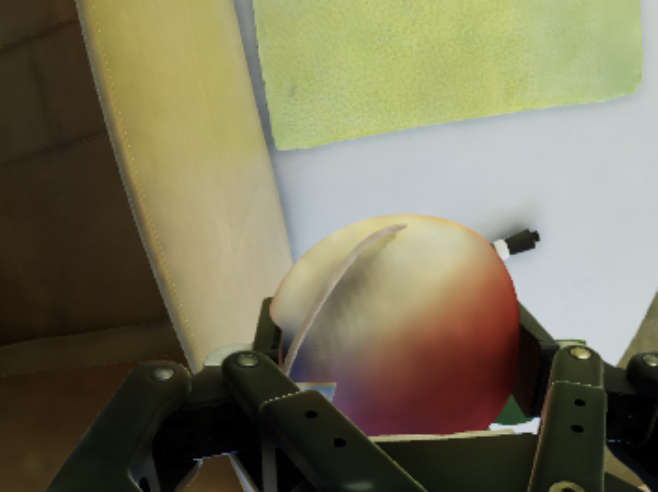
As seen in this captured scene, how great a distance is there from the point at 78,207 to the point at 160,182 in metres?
0.295

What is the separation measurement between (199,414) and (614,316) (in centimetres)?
48.5

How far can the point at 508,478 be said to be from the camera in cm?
8.1

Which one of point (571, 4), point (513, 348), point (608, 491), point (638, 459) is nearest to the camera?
point (608, 491)

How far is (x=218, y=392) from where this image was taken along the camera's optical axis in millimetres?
111

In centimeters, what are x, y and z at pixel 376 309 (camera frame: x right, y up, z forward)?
(1.1, -1.4, 12.0)

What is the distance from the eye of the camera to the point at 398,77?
399 mm

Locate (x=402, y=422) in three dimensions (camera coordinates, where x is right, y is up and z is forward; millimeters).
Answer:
(18, -43, 125)

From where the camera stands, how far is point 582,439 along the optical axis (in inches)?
3.16

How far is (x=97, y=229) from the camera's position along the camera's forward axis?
0.445 m

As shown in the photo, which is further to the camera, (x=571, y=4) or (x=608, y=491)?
(x=571, y=4)

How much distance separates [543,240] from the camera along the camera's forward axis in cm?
45.0

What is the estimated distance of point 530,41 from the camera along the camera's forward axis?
384 mm

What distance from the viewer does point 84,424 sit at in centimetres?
33.0

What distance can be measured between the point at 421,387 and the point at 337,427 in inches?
1.64

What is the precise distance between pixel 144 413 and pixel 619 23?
17.70 inches

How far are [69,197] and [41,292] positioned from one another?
0.109m

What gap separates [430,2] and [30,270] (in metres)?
0.430

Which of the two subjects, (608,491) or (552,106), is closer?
(608,491)

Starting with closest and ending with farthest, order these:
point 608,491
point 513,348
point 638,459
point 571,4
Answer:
point 608,491 → point 638,459 → point 513,348 → point 571,4

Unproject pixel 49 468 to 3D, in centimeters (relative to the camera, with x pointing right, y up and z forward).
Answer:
(-18.0, -14.1, 28.9)

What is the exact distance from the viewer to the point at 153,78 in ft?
0.644
